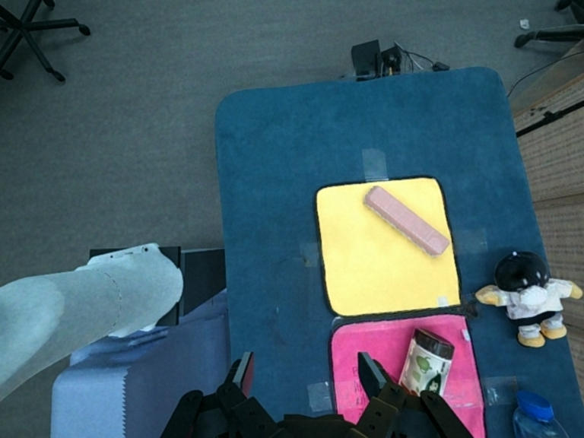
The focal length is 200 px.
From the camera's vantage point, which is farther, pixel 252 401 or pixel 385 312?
pixel 385 312

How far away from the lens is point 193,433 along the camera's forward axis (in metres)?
0.107

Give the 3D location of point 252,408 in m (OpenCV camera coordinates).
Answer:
(-0.020, 0.095, 0.100)

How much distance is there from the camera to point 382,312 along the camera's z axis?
0.427 metres

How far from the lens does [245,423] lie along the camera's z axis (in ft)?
0.302

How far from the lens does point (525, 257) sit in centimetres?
38.9

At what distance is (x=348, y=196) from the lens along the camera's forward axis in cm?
45.6

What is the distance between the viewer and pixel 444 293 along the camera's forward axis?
0.428 m

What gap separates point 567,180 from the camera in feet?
2.581

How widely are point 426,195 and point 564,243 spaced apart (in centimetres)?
83.5

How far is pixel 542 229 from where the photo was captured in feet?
2.792

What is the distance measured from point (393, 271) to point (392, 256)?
31 millimetres

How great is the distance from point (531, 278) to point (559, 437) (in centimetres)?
26.4

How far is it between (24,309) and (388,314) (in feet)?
1.802

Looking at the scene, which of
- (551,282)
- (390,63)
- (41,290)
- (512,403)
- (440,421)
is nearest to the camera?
(440,421)

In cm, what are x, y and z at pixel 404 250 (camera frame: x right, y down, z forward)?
(24.8, 7.0, 44.0)

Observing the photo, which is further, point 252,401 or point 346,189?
point 346,189
